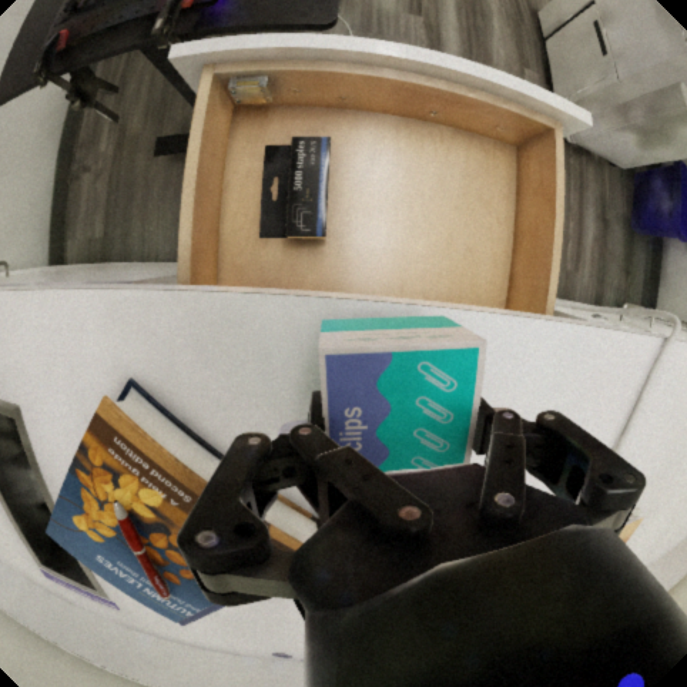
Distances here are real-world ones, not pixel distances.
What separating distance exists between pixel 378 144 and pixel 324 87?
0.09 m

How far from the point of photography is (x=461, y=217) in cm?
34.5

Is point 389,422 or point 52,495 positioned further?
point 52,495

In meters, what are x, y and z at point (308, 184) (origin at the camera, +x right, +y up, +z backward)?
(-0.035, 0.160, -0.297)

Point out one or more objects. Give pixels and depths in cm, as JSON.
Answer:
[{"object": "blue bin", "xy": [672, 213], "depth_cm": 78.9}, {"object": "black box", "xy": [297, 195], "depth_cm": 30.0}, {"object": "red pen", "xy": [136, 546], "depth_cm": 18.7}]

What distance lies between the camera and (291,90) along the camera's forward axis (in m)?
0.26

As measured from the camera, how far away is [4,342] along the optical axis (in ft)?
0.62

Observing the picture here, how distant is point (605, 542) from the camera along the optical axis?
0.107ft

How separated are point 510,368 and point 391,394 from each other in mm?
146

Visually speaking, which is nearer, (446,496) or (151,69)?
(446,496)

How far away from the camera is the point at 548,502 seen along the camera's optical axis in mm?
71

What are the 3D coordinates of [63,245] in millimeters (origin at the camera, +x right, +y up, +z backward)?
(-1127, 394, -913)

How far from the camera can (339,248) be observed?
13.63 inches

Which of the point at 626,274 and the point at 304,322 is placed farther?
the point at 626,274

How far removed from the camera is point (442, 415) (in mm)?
133

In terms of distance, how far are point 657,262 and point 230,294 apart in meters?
1.89

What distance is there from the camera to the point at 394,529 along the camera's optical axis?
6.5 cm

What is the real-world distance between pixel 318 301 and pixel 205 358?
0.09m
